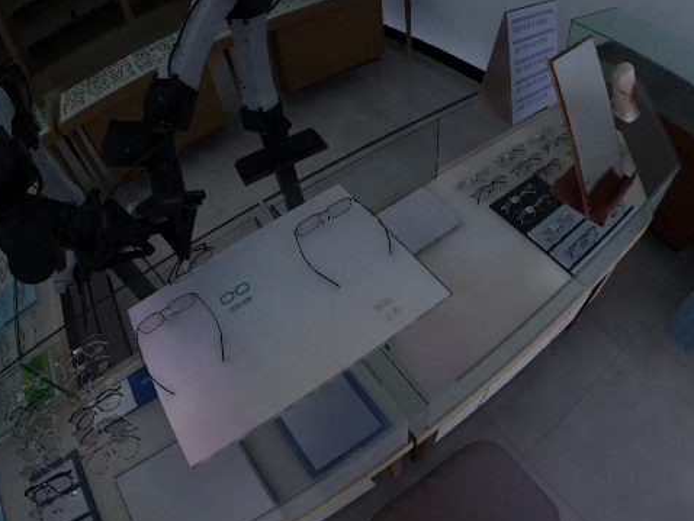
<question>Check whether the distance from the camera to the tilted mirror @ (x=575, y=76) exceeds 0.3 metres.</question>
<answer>yes</answer>
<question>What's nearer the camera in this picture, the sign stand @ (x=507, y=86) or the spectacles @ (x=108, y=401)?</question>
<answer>the spectacles</answer>
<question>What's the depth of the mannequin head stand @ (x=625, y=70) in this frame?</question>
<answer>approx. 0.830 metres</answer>
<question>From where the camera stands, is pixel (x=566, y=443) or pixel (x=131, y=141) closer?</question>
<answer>pixel (x=131, y=141)</answer>
